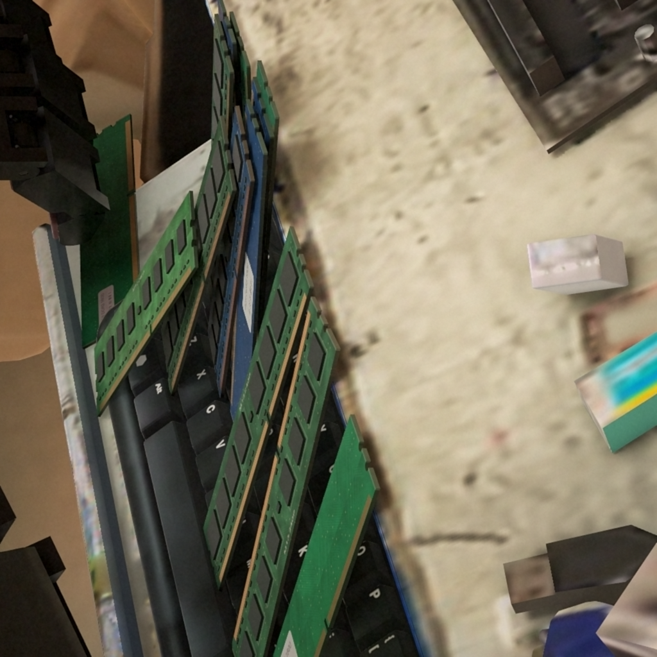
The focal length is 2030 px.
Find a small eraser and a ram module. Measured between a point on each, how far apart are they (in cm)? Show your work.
Small eraser: pixel (582, 265), depth ≈ 54.2 cm
Ram module: pixel (114, 354), depth ≈ 79.2 cm
Difference in the image plane ≈ 15.3 cm
Depth difference = 79.2 - 54.2 = 25.0 cm
Distance = √(difference in the image plane² + depth difference²) = √(15.3² + 25.0²) = 29.3 cm
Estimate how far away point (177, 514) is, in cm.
72.0
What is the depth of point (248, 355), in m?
0.684
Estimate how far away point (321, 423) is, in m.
0.596
